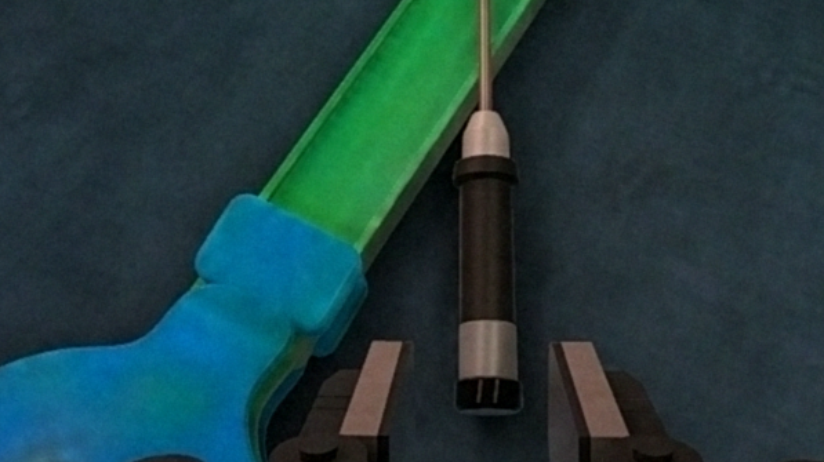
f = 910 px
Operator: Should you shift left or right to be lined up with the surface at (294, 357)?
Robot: Left, as far as I can tell.
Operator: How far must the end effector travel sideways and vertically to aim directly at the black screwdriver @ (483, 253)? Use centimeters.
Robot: Move 0.1 centimetres to the right and 1.6 centimetres up to align with the black screwdriver @ (483, 253).
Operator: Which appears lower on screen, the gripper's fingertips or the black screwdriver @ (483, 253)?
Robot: In the photo, the gripper's fingertips appear lower than the black screwdriver @ (483, 253).
